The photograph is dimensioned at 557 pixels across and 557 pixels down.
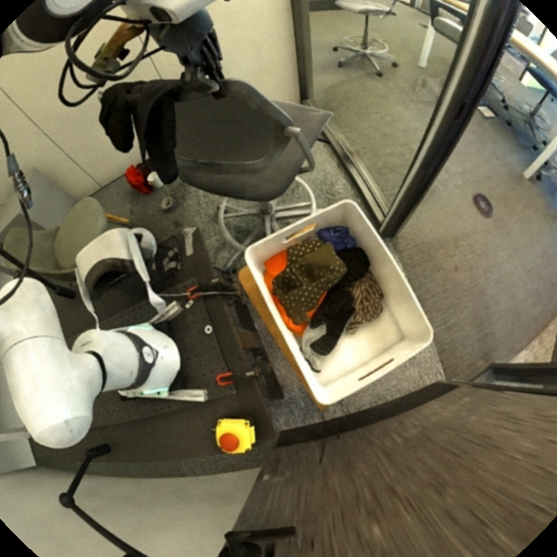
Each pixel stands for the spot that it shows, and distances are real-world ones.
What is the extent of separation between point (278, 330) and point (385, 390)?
884mm

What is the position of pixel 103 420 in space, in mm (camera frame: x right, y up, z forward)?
(-521, -426, 546)

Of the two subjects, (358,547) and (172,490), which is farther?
(172,490)

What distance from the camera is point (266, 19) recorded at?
102.2 cm

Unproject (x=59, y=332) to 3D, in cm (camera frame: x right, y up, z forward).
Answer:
(-30.1, -7.5, 25.2)

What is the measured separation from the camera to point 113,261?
45.9cm

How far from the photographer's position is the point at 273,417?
1207mm

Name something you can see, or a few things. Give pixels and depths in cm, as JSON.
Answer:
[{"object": "office chair", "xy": [220, 150], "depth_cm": 55.0}, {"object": "headset", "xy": [115, 254], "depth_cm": 45.7}, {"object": "clamp", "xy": [253, 371], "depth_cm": 52.1}, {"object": "black sock", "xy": [314, 336], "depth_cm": 58.9}, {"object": "white plastic storage bin", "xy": [337, 376], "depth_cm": 62.1}, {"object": "dark clothing", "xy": [116, 126], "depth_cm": 36.2}]

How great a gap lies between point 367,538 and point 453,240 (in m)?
1.617

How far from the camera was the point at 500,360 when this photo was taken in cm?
109.7

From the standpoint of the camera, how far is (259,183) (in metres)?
0.726

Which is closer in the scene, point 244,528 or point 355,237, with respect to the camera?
point 244,528

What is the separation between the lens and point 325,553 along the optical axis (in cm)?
25.2

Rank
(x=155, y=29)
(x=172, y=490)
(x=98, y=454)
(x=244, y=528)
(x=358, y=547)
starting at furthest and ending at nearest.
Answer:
(x=172, y=490)
(x=98, y=454)
(x=244, y=528)
(x=358, y=547)
(x=155, y=29)

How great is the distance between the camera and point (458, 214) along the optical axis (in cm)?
139.3

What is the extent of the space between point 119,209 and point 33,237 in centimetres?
80.2

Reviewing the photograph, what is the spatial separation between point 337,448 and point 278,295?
65.0 centimetres

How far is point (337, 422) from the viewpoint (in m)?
1.073
